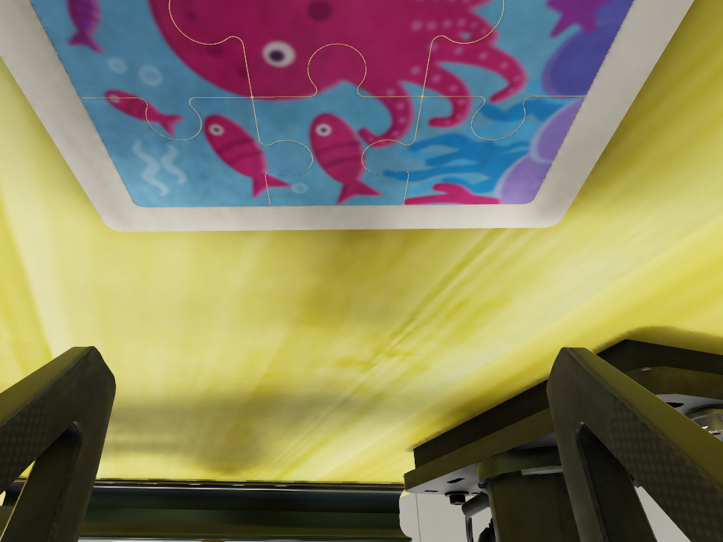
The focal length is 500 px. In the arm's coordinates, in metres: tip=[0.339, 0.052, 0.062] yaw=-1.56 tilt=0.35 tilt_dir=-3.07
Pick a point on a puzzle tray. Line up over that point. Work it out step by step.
Puzzle tray: at (21, 30)
Going straight down, the gripper lands at: (329, 217)
Gap right in the picture ≈ -0.047 m
Gap up in the picture ≈ 0.054 m
Picture right, in the arm's axes = (cos(yaw), sin(yaw)) = (cos(-1.56), sin(-1.56)) = (0.011, -1.000)
Picture up, in the arm's axes = (-sin(yaw), cos(yaw)) = (1.000, 0.011)
Move = gap right * picture right + gap up * picture up = -0.047 * (0.011, -1.000) + 0.054 * (1.000, 0.011) = (0.053, 0.048) m
Target = tip + move = (0.339, 0.052) + (0.053, 0.048) = (0.392, 0.100) m
Distance to move = sqrt(0.053^2 + 0.048^2) = 0.072 m
Lined up before moving (within 0.02 m)? 0.072 >= 0.02, so no
